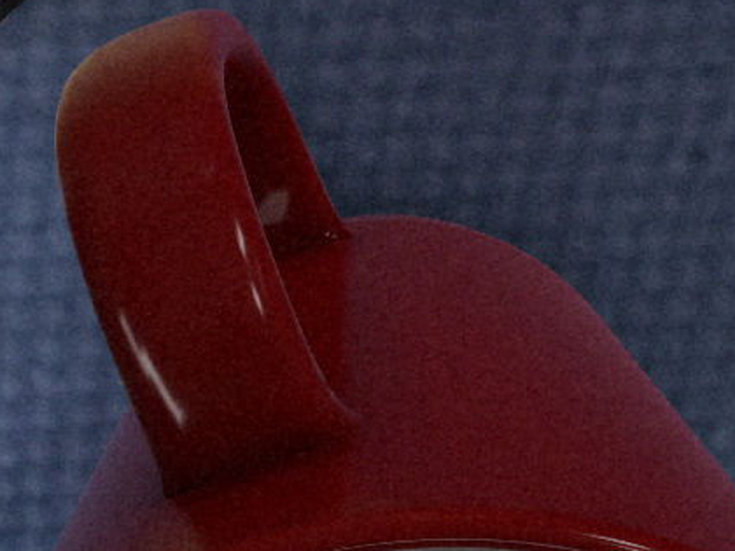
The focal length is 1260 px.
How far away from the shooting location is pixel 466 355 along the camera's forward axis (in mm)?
96

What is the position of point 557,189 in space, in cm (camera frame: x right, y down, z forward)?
(2.6, -1.2, 17.3)

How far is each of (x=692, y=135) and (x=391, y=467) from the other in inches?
4.33

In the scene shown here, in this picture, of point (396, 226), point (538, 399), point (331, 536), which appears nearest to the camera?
point (331, 536)

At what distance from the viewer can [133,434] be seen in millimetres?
106

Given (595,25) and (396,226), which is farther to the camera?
(595,25)

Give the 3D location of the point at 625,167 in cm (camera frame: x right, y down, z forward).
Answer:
(3.5, -1.5, 17.2)

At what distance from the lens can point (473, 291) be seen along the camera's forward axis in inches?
4.63

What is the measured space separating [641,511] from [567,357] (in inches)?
1.25

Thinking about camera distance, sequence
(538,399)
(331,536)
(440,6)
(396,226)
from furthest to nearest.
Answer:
(440,6), (396,226), (538,399), (331,536)

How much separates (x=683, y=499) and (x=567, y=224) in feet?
0.322

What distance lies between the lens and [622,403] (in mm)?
97

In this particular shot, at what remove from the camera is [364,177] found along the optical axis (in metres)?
0.172

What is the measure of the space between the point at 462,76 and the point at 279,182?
1.74 inches

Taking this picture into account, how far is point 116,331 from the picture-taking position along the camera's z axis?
77mm

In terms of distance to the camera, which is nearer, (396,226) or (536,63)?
(396,226)

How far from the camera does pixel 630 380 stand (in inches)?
4.28

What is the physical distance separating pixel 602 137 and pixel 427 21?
28mm

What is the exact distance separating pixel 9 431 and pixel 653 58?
103 millimetres

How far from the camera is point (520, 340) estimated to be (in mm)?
104

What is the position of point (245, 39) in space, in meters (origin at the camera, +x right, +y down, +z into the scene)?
(-0.011, -0.021, 0.111)

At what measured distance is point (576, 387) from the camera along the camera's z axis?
0.312 ft

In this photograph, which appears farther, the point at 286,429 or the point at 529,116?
the point at 529,116
